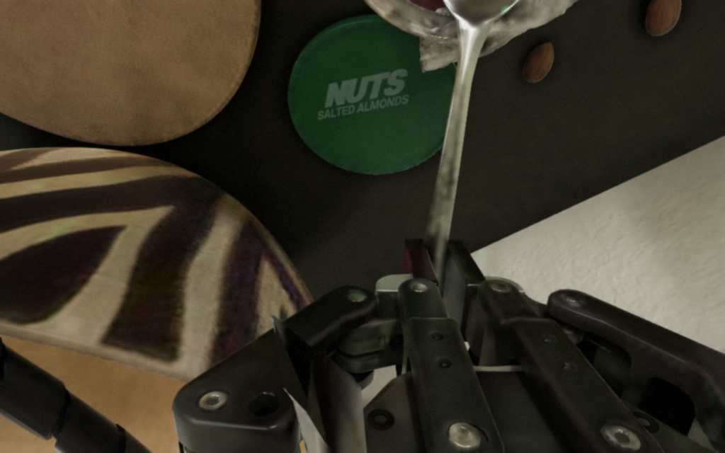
Q1. Compute the x-y correction (end-effector frame, no approach) needed to point the gripper at the almond at (533,66). In centimeters, please. Round it. Tell me briefly.
A1. Approximately 6 cm to the right and 7 cm up.

Q2. In gripper-forward terms, how far away is the almond at (533,66) from the tips? In centimeters, please. Round it. Tell me briefly.
A2. Looks like 6 cm.

